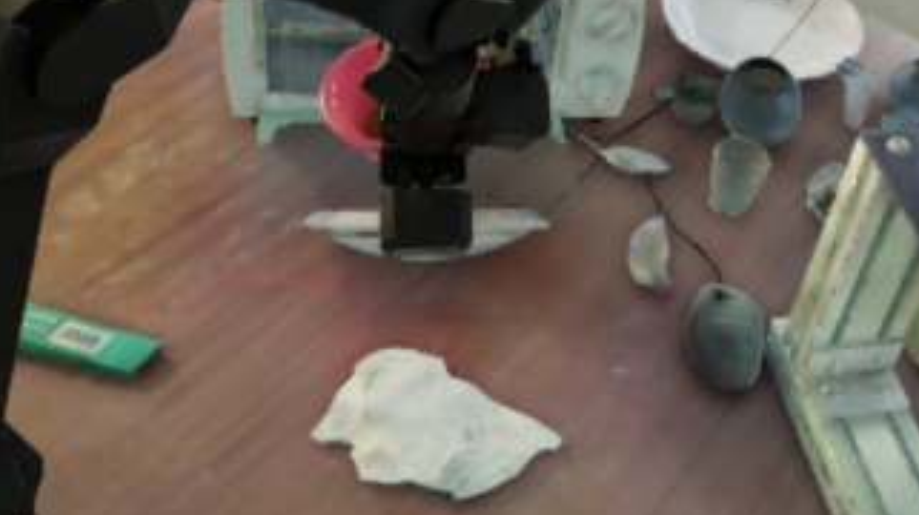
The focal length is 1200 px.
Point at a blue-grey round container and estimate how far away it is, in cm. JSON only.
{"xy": [748, 110], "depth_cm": 113.9}
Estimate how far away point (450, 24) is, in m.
0.66
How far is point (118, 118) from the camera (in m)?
1.11
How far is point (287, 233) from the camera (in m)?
1.03
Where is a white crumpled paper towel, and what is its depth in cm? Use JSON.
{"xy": [402, 387], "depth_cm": 91.2}
